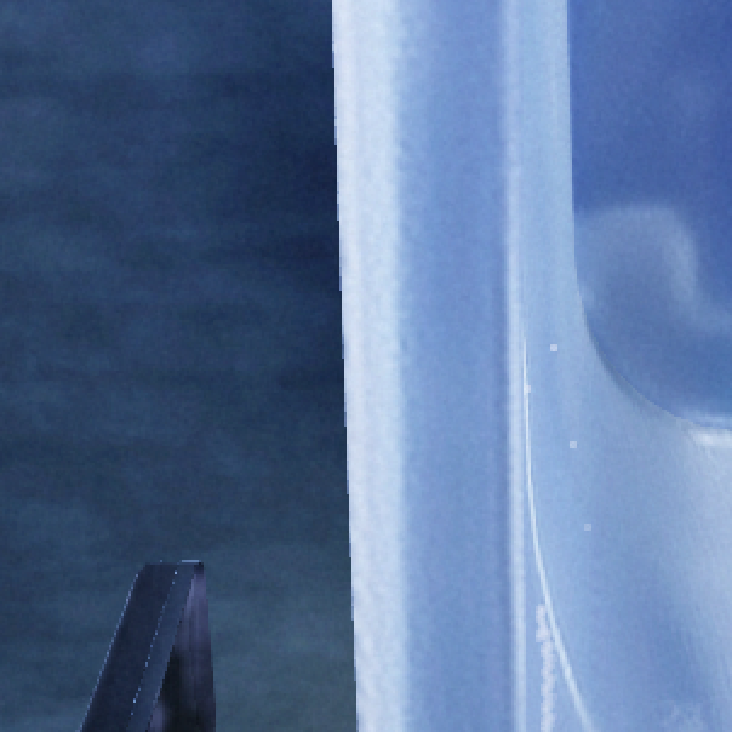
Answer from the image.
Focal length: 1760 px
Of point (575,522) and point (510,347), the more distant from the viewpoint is point (575,522).
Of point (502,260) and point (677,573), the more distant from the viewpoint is point (677,573).
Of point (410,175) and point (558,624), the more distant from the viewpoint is point (558,624).
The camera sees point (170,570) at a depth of 17.7 cm.
